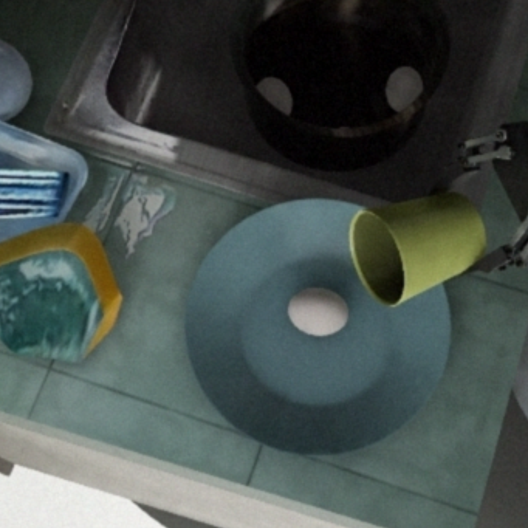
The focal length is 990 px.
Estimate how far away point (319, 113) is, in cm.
112.6
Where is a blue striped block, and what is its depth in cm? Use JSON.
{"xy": [22, 189], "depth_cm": 92.0}
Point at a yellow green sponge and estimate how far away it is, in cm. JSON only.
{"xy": [75, 301], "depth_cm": 86.3}
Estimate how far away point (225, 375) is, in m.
0.863
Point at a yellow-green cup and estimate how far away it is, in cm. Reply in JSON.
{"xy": [387, 240], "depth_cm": 84.1}
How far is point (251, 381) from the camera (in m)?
0.872
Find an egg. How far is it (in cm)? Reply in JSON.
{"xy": [310, 302], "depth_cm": 86.0}
